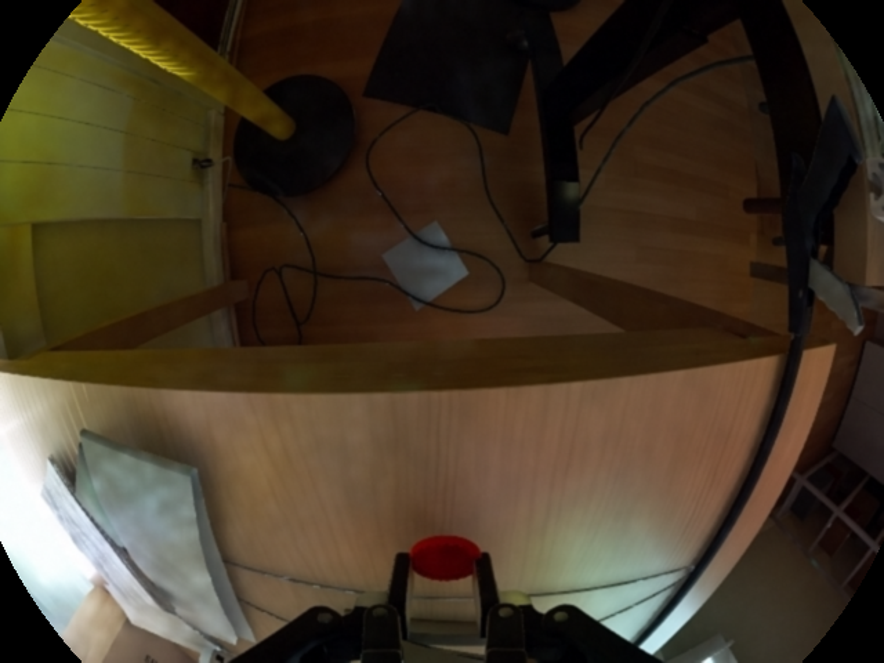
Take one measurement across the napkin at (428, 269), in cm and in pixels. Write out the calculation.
True size: about 16.5 cm
Edges: (407, 238), (443, 291)
Apparent size = sqrt((443 - 407)^2 + (291 - 238)^2) = 64 px
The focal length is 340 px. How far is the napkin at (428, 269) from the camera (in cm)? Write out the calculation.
Distance from the camera = focal length * true size / apparent size = 340 * 16.5 / 64 = 87.7 cm
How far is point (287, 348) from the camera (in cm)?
22.0
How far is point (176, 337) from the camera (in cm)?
62.8
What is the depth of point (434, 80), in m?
0.709
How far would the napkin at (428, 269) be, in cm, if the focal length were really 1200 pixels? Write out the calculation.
Distance from the camera = focal length * true size / apparent size = 1200 * 16.5 / 64 = 309.4 cm
